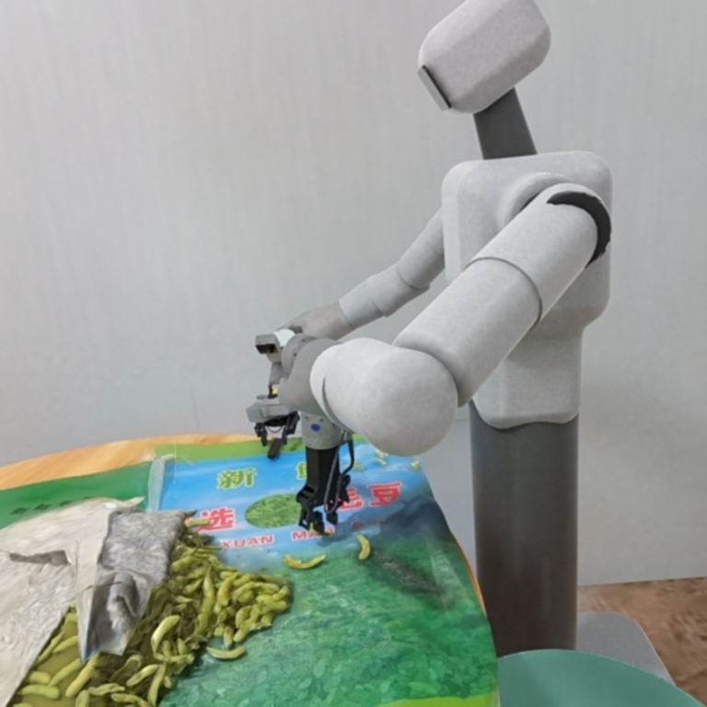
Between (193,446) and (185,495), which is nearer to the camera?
(185,495)

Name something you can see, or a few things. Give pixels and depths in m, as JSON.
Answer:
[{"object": "gray cloth", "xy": [122, 550], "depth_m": 0.746}]

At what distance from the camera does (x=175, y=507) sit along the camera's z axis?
1.035 metres

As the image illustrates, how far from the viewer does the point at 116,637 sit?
2.126 feet

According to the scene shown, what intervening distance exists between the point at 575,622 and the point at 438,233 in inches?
28.76

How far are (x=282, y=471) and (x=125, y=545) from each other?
0.389 metres

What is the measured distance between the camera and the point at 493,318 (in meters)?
0.528

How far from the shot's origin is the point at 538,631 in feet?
3.286

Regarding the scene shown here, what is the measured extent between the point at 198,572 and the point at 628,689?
0.544 metres

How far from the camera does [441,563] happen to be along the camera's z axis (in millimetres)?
831

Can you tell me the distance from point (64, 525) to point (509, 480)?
626 mm

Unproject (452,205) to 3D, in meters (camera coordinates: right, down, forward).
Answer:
(0.137, -0.205, 0.849)

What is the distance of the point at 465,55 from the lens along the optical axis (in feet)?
2.473

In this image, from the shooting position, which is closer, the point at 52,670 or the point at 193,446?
the point at 52,670

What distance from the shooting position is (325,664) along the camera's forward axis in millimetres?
679

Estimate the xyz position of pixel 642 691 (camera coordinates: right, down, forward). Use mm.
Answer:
(345, 404, 732)

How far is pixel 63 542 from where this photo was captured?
746 mm

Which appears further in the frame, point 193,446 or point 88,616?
point 193,446
